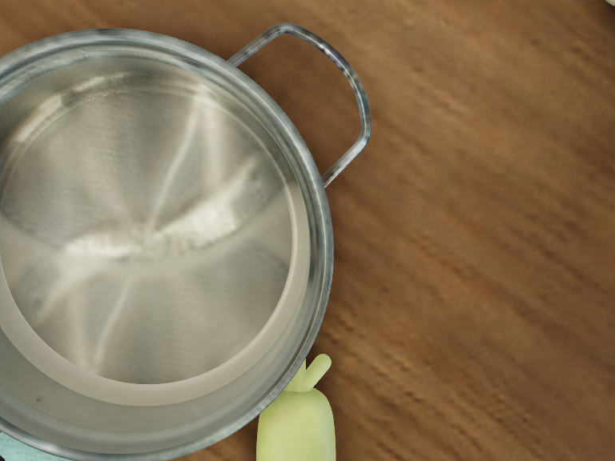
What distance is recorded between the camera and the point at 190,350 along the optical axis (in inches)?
6.98

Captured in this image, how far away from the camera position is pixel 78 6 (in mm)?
172

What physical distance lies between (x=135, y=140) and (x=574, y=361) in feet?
0.440

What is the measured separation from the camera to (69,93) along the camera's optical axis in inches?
6.67

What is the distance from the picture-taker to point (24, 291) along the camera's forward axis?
17.5 cm

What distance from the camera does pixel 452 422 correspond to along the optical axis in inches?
7.14

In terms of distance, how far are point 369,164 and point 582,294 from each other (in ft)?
0.224

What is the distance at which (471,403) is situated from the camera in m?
0.181

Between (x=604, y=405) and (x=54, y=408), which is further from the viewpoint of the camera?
(x=604, y=405)

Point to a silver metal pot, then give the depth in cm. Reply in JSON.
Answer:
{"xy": [120, 240], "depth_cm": 17.5}

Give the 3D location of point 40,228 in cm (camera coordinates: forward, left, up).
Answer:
(17.4, 7.3, 0.1)

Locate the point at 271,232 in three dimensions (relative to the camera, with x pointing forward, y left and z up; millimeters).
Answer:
(175, 10, -1)

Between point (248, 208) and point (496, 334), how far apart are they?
0.076 meters

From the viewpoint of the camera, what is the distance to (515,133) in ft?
0.576

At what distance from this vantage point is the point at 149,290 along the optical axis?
17.6 cm

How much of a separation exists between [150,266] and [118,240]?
0.011 m
